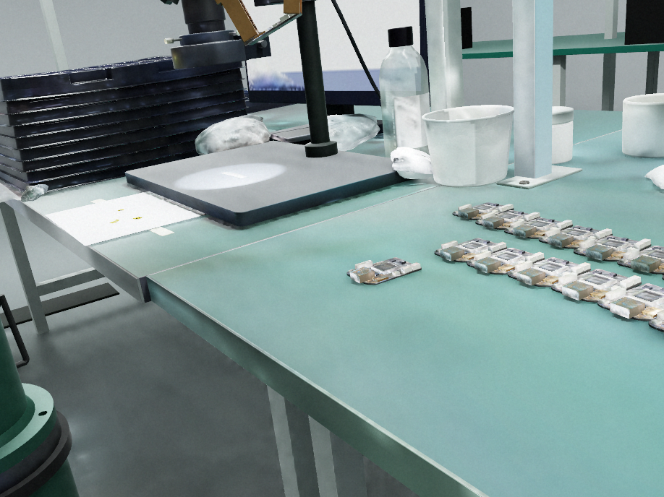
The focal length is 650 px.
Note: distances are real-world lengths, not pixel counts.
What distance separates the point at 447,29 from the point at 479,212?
0.917 feet

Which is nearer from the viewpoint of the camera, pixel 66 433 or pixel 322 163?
pixel 66 433

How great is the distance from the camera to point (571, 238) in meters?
0.54

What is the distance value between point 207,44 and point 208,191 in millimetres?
177

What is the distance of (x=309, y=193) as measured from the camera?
2.438 ft

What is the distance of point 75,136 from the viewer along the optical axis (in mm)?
1013

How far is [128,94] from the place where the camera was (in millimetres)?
1047

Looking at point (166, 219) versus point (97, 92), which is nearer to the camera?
point (166, 219)

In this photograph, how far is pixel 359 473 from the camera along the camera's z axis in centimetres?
71.3

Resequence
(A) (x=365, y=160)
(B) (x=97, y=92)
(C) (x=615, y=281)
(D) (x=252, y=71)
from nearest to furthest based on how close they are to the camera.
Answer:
(C) (x=615, y=281) → (A) (x=365, y=160) → (B) (x=97, y=92) → (D) (x=252, y=71)

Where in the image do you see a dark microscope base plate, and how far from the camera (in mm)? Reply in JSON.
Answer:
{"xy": [262, 178], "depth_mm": 855}

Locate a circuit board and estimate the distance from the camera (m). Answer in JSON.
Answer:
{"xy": [398, 268], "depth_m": 0.530}

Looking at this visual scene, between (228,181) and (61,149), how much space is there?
323mm

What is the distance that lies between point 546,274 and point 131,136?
2.567 feet

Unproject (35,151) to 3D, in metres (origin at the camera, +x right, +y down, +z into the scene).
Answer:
(-0.446, -0.146, 0.984)

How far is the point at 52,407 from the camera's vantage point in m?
0.48

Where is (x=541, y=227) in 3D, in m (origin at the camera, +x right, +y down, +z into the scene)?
(0.189, -0.019, 0.586)

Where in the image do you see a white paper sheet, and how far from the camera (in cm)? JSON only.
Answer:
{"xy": [140, 214], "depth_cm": 80.9}

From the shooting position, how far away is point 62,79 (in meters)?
0.98

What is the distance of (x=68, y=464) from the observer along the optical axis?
50.4 cm

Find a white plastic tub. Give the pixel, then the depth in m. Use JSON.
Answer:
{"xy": [484, 134], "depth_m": 0.738}
